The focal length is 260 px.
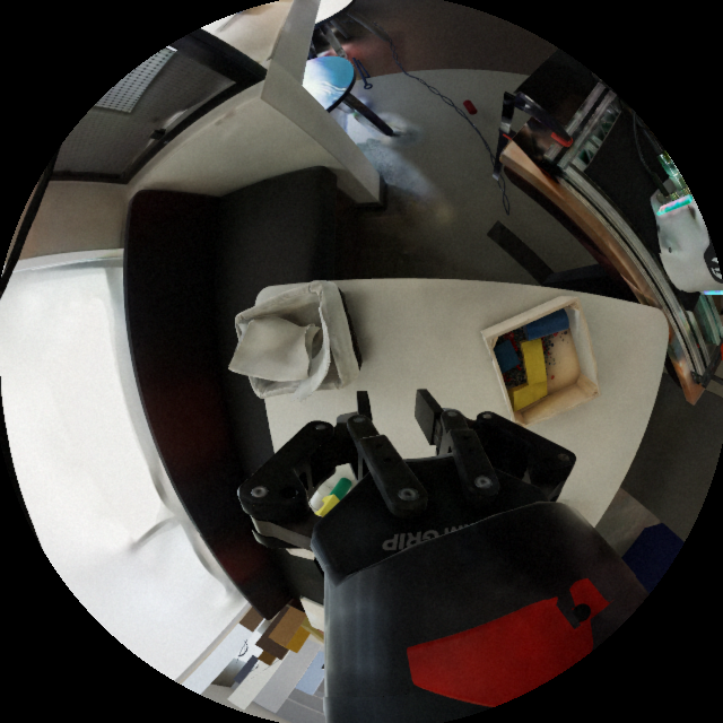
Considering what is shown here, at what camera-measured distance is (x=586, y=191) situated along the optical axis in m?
0.20

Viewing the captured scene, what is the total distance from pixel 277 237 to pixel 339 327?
1.793ft

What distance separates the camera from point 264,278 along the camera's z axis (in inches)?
29.04

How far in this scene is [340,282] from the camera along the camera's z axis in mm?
384

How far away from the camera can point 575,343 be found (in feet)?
0.87

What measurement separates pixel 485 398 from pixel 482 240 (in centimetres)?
82.1

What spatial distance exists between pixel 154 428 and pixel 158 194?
80.9cm

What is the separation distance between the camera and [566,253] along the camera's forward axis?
0.74 meters

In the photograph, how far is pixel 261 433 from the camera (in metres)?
0.92

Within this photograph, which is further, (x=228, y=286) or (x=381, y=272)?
(x=381, y=272)

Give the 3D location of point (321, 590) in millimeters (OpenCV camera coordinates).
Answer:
(-279, 1594, 1259)

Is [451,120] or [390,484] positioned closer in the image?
[390,484]

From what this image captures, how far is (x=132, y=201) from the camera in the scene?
1.523ft

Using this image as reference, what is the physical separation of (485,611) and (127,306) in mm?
968

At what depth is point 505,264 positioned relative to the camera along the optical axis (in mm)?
868

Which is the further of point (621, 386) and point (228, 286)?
point (228, 286)

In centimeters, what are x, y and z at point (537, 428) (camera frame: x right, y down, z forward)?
(27.4, 10.5, 32.3)
